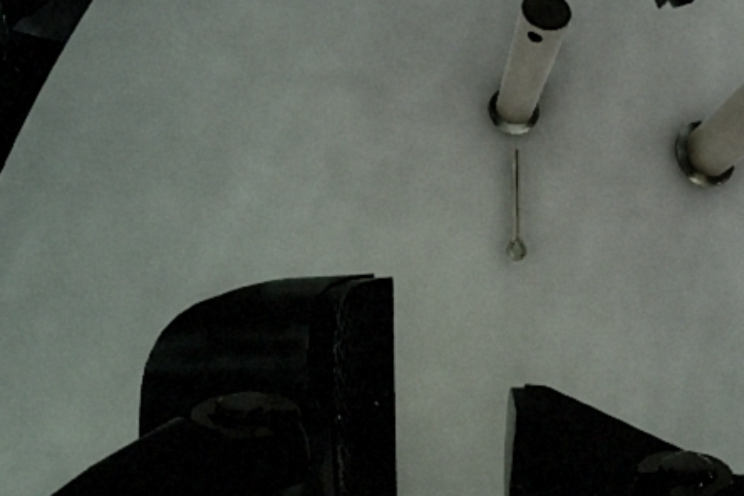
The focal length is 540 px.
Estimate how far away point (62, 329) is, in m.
0.173
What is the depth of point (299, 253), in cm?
18.2
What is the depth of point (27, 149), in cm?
19.5
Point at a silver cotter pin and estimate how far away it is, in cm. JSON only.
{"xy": [518, 228], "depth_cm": 18.1}
